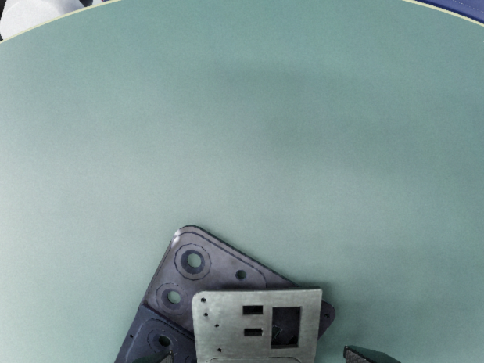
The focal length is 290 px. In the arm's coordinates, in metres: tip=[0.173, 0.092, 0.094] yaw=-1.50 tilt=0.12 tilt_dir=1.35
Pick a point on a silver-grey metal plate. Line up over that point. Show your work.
Silver-grey metal plate: at (221, 345)
Spot straight below the gripper: (265, 332)
Error right in the image ≈ -0.017 m
Error up in the image ≈ -0.006 m
Image right, in the arm's axes = (cos(yaw), sin(yaw)) = (cos(-1.50), sin(-1.50)) = (0.071, -0.997)
Image up, in the arm's axes = (-sin(yaw), cos(yaw)) = (0.997, 0.071)
Move = error right × image right + error up × image up = -0.017 × (0.071, -0.997) + (-0.006) × (0.997, 0.071) = (-0.007, 0.017) m
New position = tip + move = (0.173, 0.092) + (-0.007, 0.017) = (0.166, 0.109) m
Length of the move = √((-0.007)² + 0.017²) = 0.018 m
Already lined up (within 0.02 m)? 0.018 < 0.02, so yes
